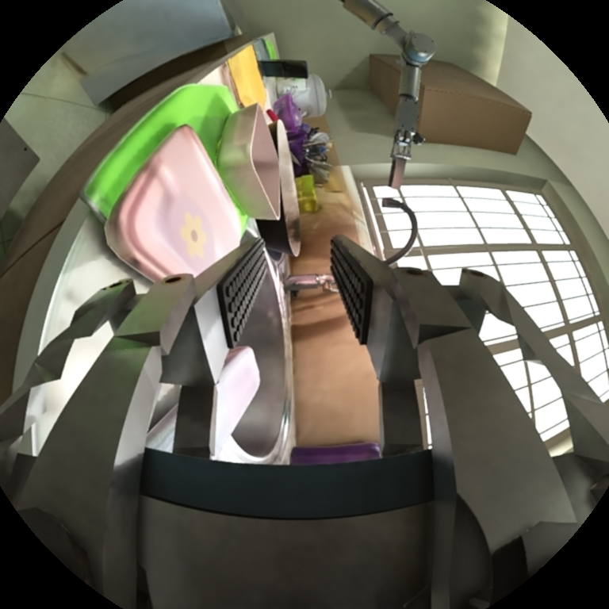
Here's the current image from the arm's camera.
Of the two, pixel [450, 128] and the yellow cloth at [248, 76], which one is farther back?
A. the yellow cloth at [248, 76] B. pixel [450, 128]
B. pixel [450, 128]
From the camera's point of view, which is nearer: pixel [250, 349] or pixel [261, 76]?
A. pixel [261, 76] B. pixel [250, 349]
B. pixel [250, 349]
Report the point-to-point distance between the yellow cloth at [248, 76] and pixel [450, 128].
A. 101.6 centimeters B. 70.2 centimeters
A. 101.6 centimeters
Q: distance between pixel [263, 124] and pixel [144, 329]?
A. 22.4 centimeters B. 38.1 centimeters
B. 38.1 centimeters
